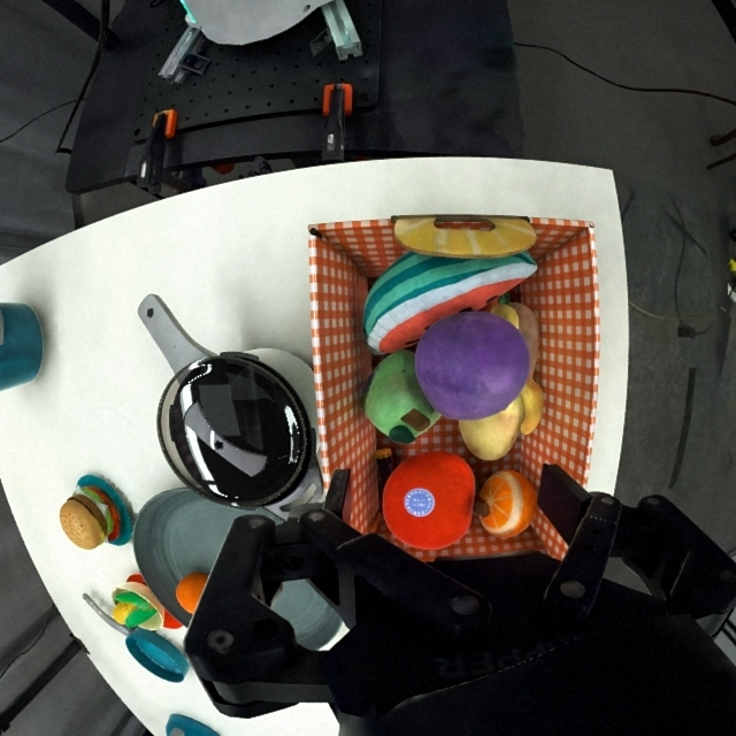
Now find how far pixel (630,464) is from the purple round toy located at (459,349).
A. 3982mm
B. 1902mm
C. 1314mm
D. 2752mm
C. 1314mm
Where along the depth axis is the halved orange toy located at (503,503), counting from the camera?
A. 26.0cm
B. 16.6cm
A. 26.0cm
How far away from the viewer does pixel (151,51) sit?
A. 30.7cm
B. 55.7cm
A. 30.7cm
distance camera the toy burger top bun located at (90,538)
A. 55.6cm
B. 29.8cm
B. 29.8cm
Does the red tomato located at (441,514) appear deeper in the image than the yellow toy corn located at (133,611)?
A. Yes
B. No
B. No
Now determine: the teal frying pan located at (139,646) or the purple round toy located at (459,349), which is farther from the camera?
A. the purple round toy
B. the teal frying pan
B. the teal frying pan
